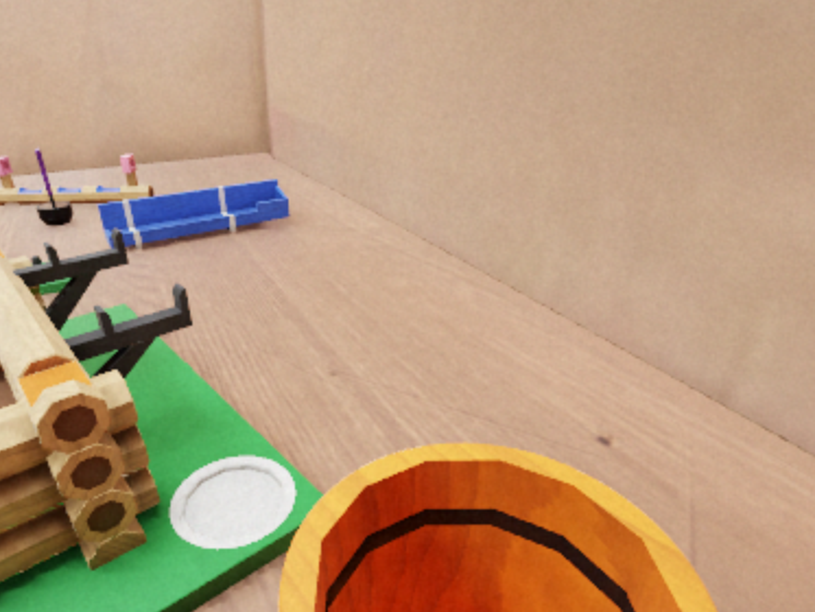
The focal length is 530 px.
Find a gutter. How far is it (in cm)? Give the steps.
Location: (228, 206)
Endpoints: (103, 228), (287, 202)
Size in the image = √((287 - 103)² + (228 - 202)²) = 186 px
True size ≈ 18.5 cm
Distance from the camera = focal length · true size / size in the image = 530 · 18.5 / 186 = 52.7 cm
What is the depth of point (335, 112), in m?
0.659
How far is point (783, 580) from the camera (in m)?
0.192
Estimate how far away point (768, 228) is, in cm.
24.7
